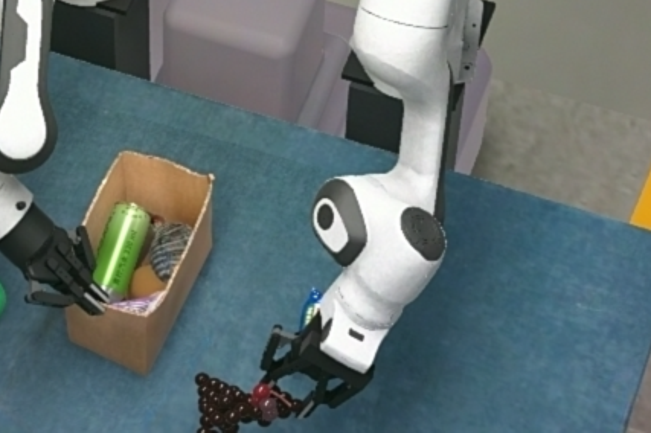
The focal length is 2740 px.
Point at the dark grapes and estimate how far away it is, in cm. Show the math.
Pixel: (229, 404)
Opposite edges: (198, 402), (303, 402)
Apparent size = 303 − 198 = 105 px
Physical size ≈ 13.3 cm
Depth = focal length × physical size ÷ apparent size = 2740 × 13.3 ÷ 105 = 347.1 cm
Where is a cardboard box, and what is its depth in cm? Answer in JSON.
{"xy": [173, 197], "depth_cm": 367.2}
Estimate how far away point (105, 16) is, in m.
3.987
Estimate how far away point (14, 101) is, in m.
3.304
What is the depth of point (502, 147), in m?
4.776
